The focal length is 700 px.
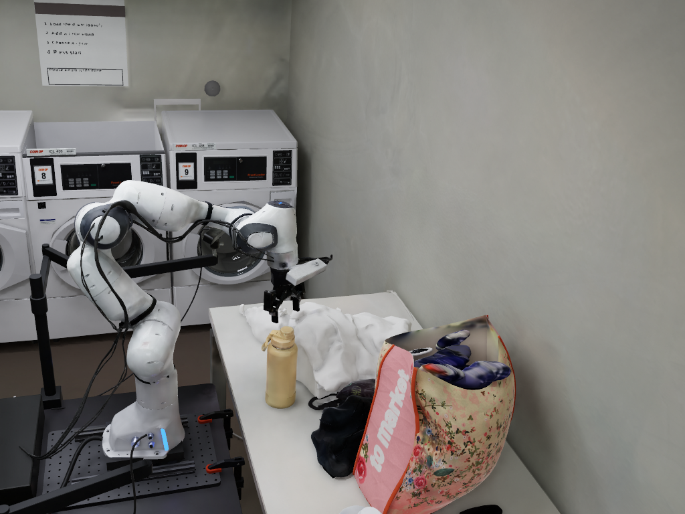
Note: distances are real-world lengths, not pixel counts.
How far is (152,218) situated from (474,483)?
1.04 metres

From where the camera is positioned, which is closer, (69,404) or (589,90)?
(589,90)

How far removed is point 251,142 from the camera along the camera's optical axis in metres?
3.76

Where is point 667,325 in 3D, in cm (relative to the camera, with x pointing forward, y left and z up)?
(145.2, -67.4, -14.2)

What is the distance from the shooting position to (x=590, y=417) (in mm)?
1717

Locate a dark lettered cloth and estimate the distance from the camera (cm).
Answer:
(366, 391), 204.8 cm

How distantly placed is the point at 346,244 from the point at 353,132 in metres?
0.55

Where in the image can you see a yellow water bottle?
(275, 377)

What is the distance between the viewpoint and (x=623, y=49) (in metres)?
1.52

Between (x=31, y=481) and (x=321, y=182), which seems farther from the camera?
(x=321, y=182)

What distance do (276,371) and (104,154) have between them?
78.10 inches

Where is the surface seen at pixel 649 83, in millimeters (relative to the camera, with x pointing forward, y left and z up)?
(1455, -638, 360)

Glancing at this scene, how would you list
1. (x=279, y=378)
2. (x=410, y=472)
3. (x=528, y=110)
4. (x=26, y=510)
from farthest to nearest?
(x=279, y=378)
(x=528, y=110)
(x=410, y=472)
(x=26, y=510)

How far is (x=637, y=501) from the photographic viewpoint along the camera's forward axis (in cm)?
157.5

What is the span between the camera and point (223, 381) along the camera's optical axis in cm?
262.4

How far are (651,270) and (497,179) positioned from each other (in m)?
0.66

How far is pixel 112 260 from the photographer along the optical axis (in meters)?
1.75

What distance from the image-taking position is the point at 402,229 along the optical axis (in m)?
2.77

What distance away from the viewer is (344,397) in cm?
208.7
